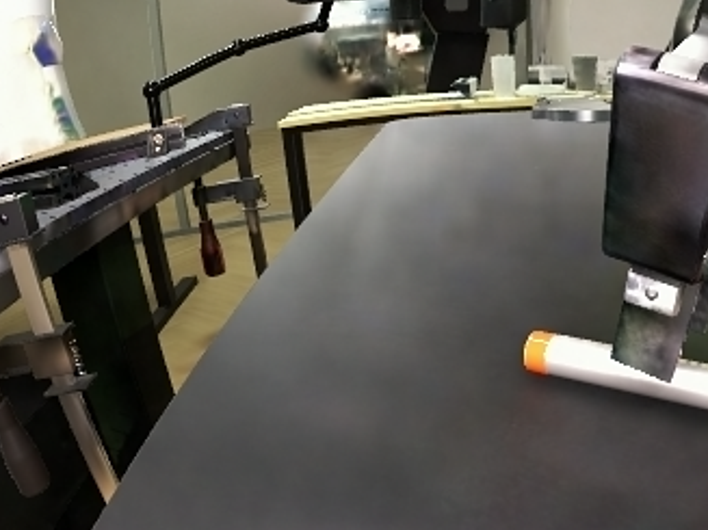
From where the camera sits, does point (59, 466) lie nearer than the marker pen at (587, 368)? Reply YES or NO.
NO.
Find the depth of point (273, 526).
19.0 cm.
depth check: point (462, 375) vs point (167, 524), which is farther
Point (462, 375).
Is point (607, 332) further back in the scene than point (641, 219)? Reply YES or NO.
YES.
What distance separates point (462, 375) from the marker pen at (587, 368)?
5.3 cm.
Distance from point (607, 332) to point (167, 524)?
20.2 cm.
